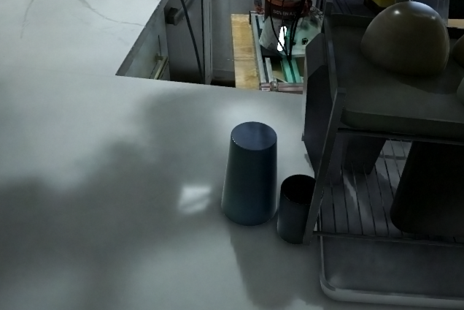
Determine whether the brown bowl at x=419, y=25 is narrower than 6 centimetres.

No.

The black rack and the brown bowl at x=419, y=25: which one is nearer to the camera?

The brown bowl.

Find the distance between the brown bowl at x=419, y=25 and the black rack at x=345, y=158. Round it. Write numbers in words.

Twenty-four centimetres.

